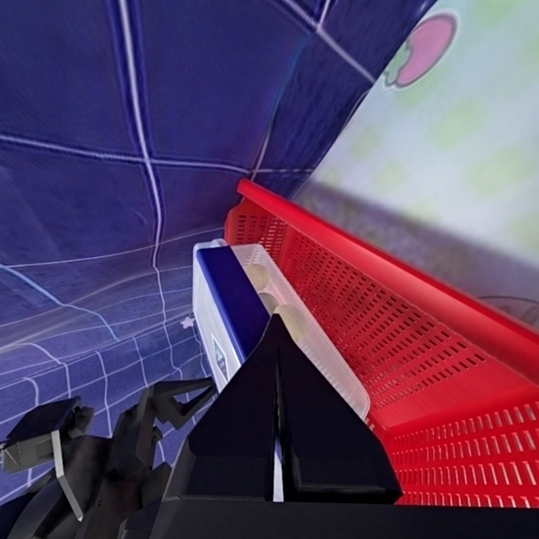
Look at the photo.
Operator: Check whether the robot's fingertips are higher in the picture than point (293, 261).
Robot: No.
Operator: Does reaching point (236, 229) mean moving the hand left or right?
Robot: Left, that's it.
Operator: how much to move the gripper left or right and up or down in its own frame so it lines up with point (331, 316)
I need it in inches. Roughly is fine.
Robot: It's 3 inches to the right and 4 inches down.
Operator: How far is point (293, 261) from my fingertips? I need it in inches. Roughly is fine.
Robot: Estimated at 7 inches.
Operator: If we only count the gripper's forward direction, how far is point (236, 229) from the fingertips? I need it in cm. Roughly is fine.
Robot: Looks like 16 centimeters.
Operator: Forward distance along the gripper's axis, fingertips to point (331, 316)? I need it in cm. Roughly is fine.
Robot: About 10 centimeters along the axis.
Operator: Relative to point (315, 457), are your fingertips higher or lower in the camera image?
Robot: In the camera image, the fingertips appear higher than point (315, 457).
